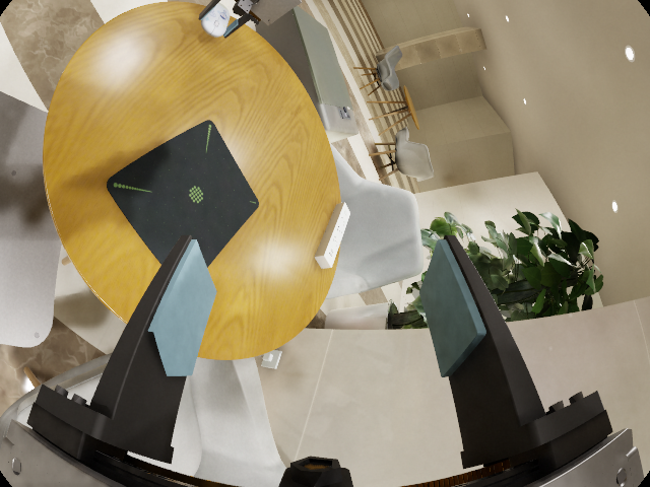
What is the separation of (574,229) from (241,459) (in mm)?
1928

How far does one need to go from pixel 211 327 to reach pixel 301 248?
0.31 meters

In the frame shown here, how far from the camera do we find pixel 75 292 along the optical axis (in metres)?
0.68

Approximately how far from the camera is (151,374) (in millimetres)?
58

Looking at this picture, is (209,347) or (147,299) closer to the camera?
(147,299)

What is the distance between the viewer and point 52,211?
0.20 metres

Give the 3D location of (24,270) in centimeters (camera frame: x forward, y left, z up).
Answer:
(32.3, 63.4, -5.7)

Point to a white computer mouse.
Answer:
(217,17)

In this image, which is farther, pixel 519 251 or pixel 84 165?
pixel 519 251

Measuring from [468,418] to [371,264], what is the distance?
4.378ft

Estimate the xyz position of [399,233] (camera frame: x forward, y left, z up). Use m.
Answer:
(1.421, -0.398, 0.051)

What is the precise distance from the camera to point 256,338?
0.48 metres

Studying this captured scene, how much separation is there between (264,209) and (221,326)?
0.842 feet

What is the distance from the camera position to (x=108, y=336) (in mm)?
761

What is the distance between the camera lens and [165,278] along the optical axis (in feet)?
0.24

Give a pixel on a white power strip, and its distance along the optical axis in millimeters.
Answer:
(340, 215), 806 millimeters

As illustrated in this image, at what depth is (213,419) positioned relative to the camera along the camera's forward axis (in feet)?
2.02

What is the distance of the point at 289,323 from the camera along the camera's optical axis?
1.899ft

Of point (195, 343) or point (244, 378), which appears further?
point (244, 378)
